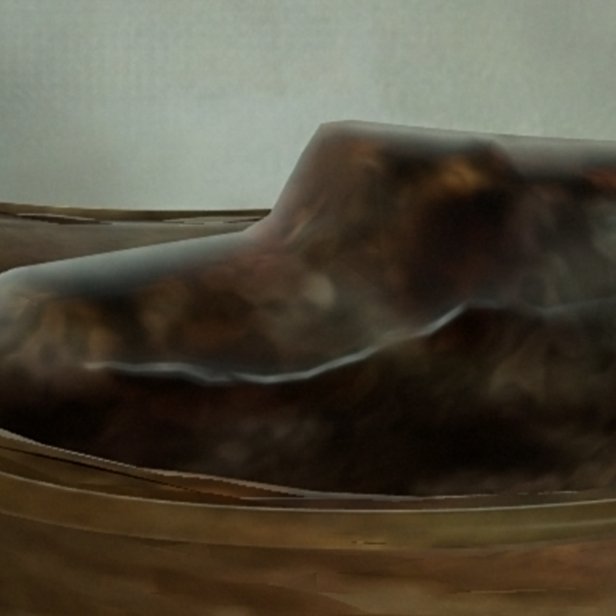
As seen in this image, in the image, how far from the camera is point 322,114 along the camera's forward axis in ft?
3.670

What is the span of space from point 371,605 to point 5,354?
0.412 ft

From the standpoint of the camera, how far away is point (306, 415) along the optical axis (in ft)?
2.404

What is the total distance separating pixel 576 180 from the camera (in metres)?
0.769

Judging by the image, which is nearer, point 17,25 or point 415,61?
point 17,25

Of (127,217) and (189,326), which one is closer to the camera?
(189,326)

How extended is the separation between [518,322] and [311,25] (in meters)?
0.378

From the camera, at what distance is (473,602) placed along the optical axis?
61.9 cm

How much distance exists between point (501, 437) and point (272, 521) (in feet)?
0.653

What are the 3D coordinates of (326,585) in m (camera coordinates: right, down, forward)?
(0.003, 0.044, 0.618)

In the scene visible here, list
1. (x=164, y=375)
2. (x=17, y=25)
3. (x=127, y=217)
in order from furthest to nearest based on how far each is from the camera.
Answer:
(x=17, y=25), (x=127, y=217), (x=164, y=375)

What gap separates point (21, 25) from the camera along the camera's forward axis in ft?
3.465

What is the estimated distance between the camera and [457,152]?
764 mm

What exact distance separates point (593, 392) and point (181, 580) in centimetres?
15.6

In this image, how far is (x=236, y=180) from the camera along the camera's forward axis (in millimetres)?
1104

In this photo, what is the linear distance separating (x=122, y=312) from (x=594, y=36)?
0.474 m

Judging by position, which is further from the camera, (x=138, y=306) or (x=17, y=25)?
(x=17, y=25)

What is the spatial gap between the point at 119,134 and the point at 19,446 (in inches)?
19.54

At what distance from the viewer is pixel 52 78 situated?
106.4cm

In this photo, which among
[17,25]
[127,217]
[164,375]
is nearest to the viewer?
[164,375]

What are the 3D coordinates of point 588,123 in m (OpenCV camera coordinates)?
(0.086, -0.056, 1.177)

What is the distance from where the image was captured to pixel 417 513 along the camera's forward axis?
0.563 metres

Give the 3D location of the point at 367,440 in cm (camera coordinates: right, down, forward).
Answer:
(1.1, 2.6, 74.6)
